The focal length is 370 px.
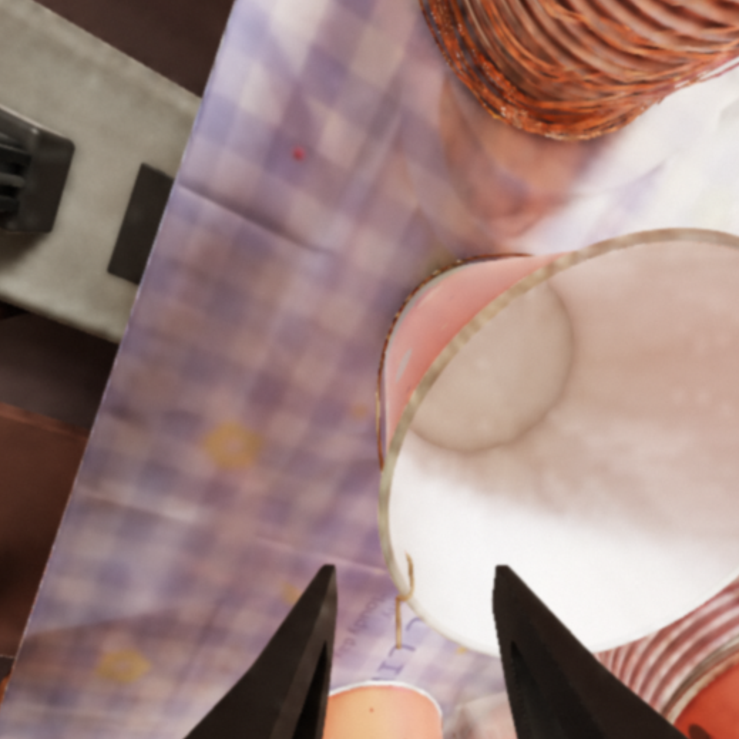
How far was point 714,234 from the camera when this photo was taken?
0.303ft

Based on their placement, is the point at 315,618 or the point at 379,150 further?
the point at 379,150

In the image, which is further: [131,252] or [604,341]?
[131,252]

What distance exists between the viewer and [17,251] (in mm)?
660

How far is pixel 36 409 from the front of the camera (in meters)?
0.97

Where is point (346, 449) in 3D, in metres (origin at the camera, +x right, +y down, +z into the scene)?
(-0.014, 0.055, 0.260)

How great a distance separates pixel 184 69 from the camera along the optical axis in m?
0.76

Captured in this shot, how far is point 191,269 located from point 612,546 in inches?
10.40

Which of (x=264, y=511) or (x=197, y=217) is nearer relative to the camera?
(x=197, y=217)

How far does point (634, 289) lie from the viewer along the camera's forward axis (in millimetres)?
163

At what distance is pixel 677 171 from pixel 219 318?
0.975ft

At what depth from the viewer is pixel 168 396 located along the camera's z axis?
0.771ft

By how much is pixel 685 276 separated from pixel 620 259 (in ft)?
0.07

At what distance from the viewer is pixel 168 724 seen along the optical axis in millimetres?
336

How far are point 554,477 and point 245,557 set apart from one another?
226 mm

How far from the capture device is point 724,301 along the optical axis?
0.421 feet

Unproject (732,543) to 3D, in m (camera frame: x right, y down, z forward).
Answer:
(0.153, 0.073, 0.146)
